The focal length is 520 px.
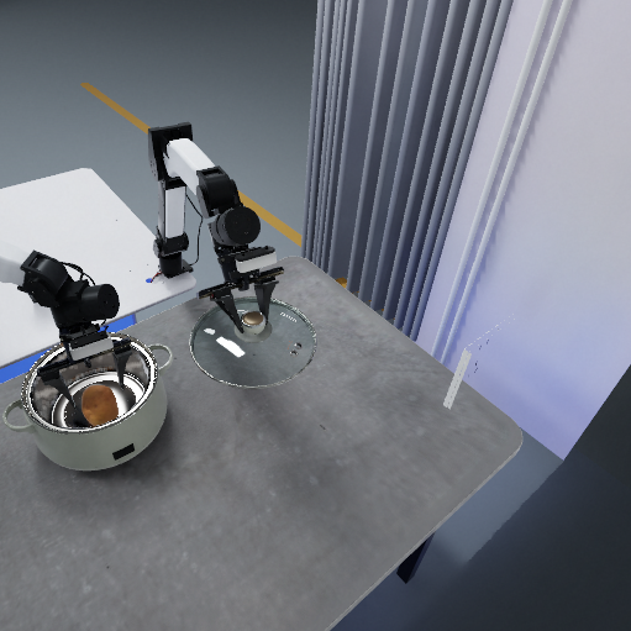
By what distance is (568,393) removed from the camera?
1.823m

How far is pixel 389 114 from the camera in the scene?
1.874 m

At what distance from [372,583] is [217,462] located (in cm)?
34.3

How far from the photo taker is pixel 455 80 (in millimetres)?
1633

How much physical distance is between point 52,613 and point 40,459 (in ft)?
0.916

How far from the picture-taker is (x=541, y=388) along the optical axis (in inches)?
74.86

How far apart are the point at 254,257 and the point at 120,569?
1.793 feet

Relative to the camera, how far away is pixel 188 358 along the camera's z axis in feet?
3.872

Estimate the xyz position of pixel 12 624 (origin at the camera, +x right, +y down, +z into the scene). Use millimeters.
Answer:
(-449, 457, 774)

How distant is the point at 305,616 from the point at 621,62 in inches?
55.34

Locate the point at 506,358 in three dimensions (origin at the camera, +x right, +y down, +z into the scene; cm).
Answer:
(70.0, 15.7, 196.4)

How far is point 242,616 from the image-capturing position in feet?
2.657

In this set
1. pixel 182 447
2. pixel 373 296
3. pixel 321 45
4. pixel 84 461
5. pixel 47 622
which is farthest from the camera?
pixel 373 296

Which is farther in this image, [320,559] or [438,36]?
[438,36]

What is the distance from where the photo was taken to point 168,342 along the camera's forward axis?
121.1 cm

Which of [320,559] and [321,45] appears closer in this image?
[320,559]

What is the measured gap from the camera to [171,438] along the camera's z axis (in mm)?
1025
